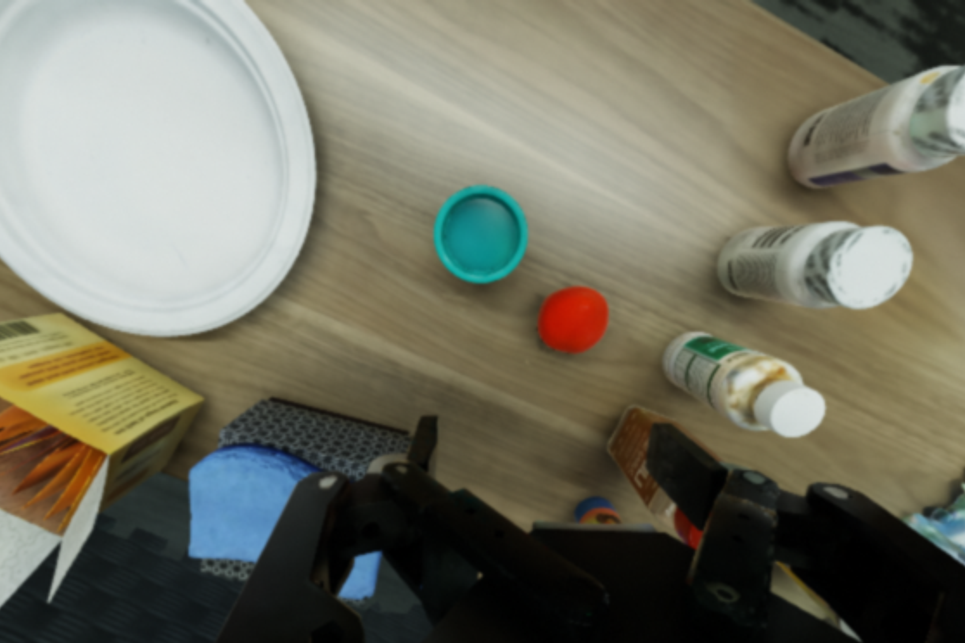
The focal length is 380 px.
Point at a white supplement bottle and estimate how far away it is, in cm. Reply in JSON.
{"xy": [761, 249], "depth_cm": 22.5}
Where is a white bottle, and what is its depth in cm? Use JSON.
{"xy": [870, 147], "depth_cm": 19.8}
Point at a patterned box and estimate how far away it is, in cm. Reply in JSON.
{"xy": [365, 441], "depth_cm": 25.8}
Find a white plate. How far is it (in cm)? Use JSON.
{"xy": [184, 203], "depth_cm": 24.9}
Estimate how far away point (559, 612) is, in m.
0.06
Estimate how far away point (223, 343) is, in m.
0.27
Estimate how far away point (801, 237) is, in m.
0.20
